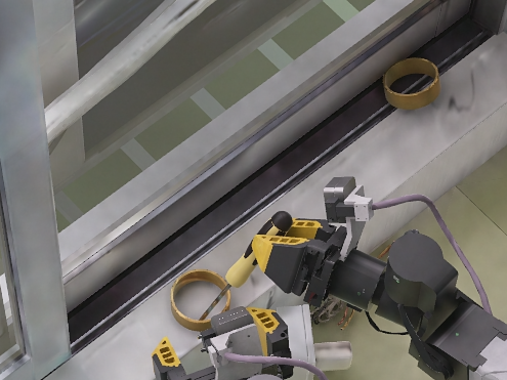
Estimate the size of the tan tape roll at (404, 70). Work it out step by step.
Real size: about 6.8 cm
Edges: (384, 89), (439, 78)
Apparent size = sqrt((439 - 384)^2 + (89 - 78)^2) = 56 px
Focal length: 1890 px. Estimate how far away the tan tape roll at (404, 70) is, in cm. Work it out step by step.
Distance from the camera = focal length * real size / apparent size = 1890 * 6.8 / 56 = 229.5 cm
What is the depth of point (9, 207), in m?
1.750
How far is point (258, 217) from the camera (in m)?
2.217
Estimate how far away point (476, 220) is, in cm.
237.0
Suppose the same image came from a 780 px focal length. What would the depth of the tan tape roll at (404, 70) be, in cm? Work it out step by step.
Distance from the camera = focal length * real size / apparent size = 780 * 6.8 / 56 = 94.7 cm
